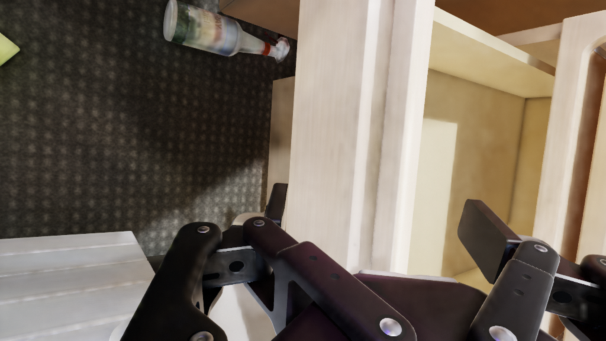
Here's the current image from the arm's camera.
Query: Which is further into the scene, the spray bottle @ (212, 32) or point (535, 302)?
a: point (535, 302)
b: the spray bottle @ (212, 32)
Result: b: the spray bottle @ (212, 32)
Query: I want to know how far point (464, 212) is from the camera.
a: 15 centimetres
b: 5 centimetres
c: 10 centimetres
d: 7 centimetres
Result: a: 15 centimetres
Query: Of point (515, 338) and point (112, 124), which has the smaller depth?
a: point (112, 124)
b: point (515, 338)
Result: b: point (515, 338)
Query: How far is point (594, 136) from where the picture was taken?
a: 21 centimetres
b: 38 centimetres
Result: b: 38 centimetres
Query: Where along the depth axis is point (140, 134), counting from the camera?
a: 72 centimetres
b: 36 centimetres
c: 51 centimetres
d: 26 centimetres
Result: a: 72 centimetres
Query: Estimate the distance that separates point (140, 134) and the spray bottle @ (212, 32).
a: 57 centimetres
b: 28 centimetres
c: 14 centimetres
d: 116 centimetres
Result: b: 28 centimetres
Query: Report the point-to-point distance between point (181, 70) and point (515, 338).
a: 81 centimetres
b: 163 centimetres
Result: a: 81 centimetres
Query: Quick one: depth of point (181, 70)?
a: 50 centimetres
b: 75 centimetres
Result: b: 75 centimetres
